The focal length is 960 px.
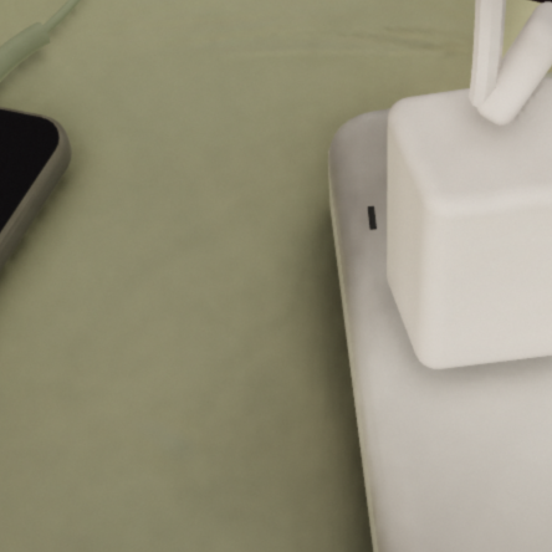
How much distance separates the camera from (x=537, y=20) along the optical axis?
0.127m

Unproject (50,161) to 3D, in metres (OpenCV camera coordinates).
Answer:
(-0.055, -0.028, 0.237)

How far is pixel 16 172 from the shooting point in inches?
9.22

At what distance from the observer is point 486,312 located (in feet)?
0.512

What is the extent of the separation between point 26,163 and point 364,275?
0.314 feet

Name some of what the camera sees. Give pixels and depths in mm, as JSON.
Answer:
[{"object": "long white charging cable", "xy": [491, 86], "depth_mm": 134}, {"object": "white charger plug", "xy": [524, 228], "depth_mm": 138}]

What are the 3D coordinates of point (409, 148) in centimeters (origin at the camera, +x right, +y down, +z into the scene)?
(2.0, -1.9, 14.1)

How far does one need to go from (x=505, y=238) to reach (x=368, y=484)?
5.5cm

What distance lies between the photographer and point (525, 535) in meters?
0.155

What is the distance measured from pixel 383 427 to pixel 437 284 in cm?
3.3

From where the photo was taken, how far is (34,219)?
23.6 cm

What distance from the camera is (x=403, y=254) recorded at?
0.525ft

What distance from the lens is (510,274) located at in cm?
14.8

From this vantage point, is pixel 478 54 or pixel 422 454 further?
pixel 422 454

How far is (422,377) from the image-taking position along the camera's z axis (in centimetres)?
17.3

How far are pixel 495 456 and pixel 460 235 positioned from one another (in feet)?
0.149

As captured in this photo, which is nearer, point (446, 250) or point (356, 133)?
point (446, 250)
